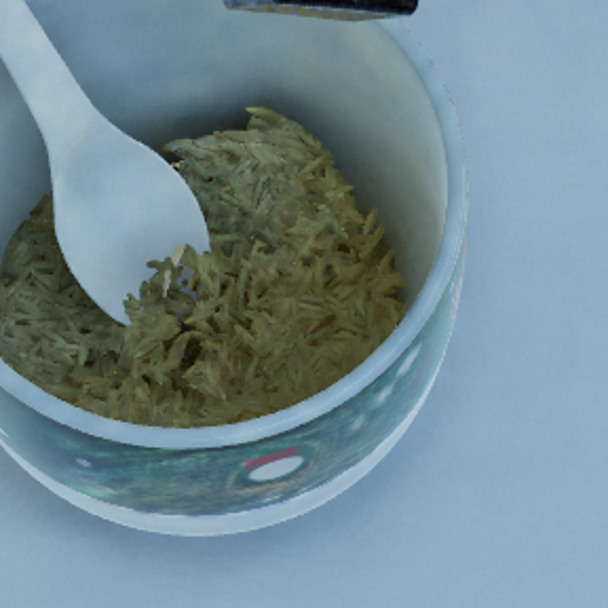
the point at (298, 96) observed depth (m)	1.21
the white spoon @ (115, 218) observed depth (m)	1.20
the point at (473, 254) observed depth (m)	1.23
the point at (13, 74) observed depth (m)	1.16
